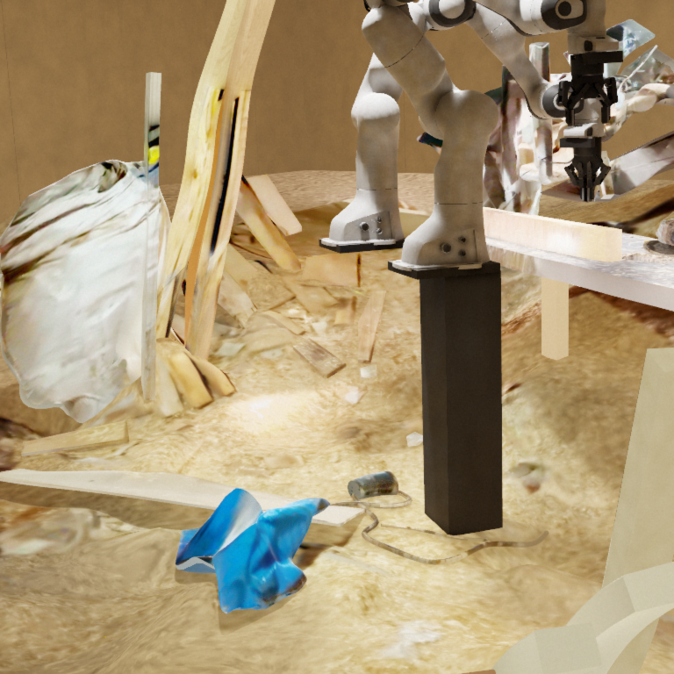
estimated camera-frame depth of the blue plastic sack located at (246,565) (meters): 2.27
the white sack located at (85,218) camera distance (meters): 3.16
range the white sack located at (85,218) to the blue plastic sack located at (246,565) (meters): 1.28
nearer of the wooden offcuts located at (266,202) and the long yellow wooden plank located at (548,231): long yellow wooden plank
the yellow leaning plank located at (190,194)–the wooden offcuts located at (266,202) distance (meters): 0.95
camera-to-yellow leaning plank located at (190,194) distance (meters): 3.23
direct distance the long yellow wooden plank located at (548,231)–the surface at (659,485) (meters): 1.51
